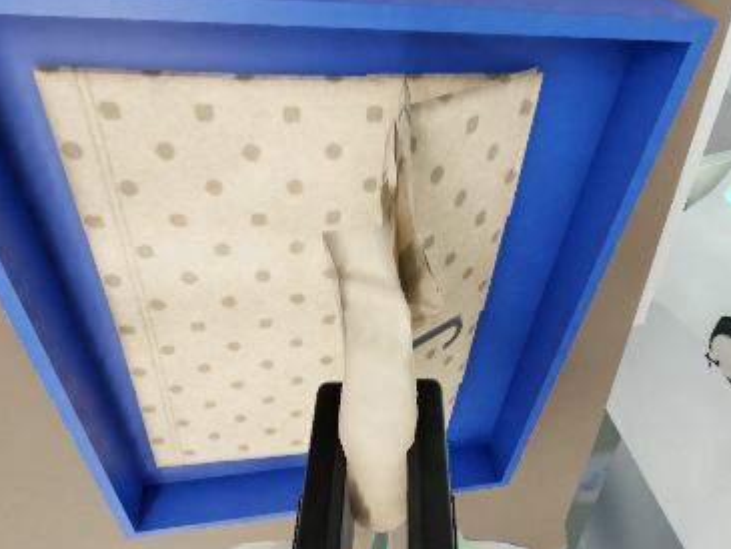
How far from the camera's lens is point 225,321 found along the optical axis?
309 millimetres

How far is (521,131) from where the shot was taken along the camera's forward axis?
0.26 metres

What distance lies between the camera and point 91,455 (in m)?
0.32

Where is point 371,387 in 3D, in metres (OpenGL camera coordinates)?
(0.001, -0.017, -0.081)

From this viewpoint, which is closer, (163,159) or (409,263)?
(409,263)

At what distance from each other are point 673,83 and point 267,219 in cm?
18.9

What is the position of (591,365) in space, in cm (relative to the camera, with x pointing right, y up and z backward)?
(17.5, -7.0, -40.8)

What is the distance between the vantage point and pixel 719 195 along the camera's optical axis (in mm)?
421

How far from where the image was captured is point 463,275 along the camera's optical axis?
0.965 ft

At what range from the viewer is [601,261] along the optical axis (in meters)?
0.28

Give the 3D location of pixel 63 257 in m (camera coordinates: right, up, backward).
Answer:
(-0.145, 0.008, -0.272)

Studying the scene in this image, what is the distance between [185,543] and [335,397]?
0.48m

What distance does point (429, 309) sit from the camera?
0.09m

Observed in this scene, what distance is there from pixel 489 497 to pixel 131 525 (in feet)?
1.07

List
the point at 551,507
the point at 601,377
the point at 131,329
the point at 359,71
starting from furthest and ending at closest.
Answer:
the point at 551,507 → the point at 601,377 → the point at 131,329 → the point at 359,71

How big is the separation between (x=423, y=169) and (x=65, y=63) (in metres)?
0.14

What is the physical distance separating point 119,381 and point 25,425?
0.08m

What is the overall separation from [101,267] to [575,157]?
244 millimetres

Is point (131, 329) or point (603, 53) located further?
point (131, 329)

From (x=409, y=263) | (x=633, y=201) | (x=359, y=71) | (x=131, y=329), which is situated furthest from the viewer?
(x=131, y=329)

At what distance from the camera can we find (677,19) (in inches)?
7.81

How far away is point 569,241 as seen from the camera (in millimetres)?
303

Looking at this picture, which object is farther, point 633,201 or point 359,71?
point 633,201
